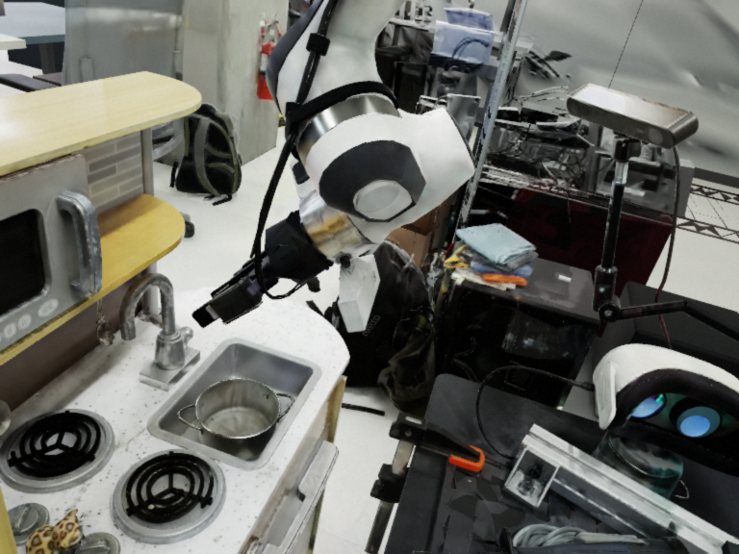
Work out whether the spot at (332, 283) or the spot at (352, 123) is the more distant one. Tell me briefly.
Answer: The spot at (332, 283) is deeper.
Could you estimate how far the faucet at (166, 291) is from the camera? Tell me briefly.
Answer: Around 80cm.
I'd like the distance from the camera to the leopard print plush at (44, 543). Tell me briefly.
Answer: Around 58cm.
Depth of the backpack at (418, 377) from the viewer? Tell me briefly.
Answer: 164cm from the camera.
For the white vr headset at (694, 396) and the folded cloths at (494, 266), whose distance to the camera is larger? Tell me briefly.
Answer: I think the folded cloths.
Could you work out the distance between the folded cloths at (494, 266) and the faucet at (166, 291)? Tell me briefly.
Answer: I'd say 101cm.
